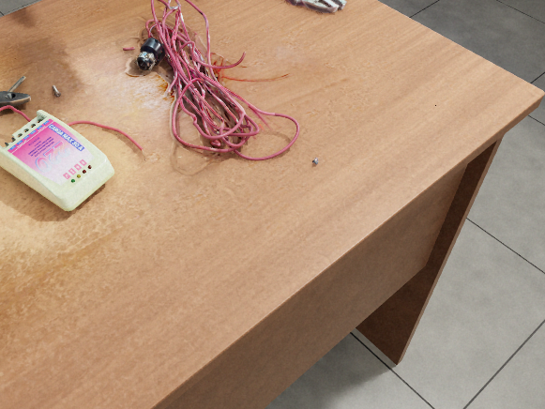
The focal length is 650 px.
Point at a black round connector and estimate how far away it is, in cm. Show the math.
Location: (155, 53)
Opposite edges: (137, 66), (161, 43)
Span in the image = √((161 - 137)² + (66 - 43)²) = 33 px
Physical span ≈ 4.3 cm
Distance = focal length × physical span / span in the image = 650 × 4.3 / 33 = 84.7 cm
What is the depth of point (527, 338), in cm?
139.8
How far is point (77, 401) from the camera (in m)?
0.546
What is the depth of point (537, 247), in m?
1.561
